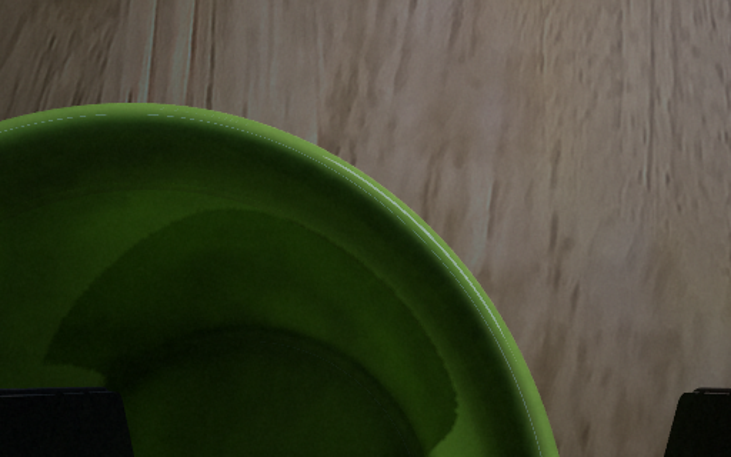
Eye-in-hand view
**what's the gap in depth from the spot at pixel (14, 426) to the spot at pixel (656, 212)
Round it.**
Roughly 12 centimeters.

**what's the gap in depth from the spot at pixel (39, 456) to the spot at pixel (583, 282)
Round it.**
Roughly 11 centimeters.

**Find the real distance, not the image one, between the spot at pixel (14, 426) and the spot at pixel (583, 282). Round it.**
Roughly 14 centimeters.

**Tell me the distance between the camera and the spot at pixel (436, 136). Round it.**
Roughly 19 centimeters.

**Depth to the spot at pixel (550, 279), please. Round it.**
Roughly 18 centimeters.

**So how far away from us is the spot at pixel (344, 23) in this picture? Round it.**
Roughly 20 centimeters.

**Based on this photo, what's the distance between the spot at pixel (550, 279) and the spot at pixel (344, 23)? Round it.**
Roughly 7 centimeters.

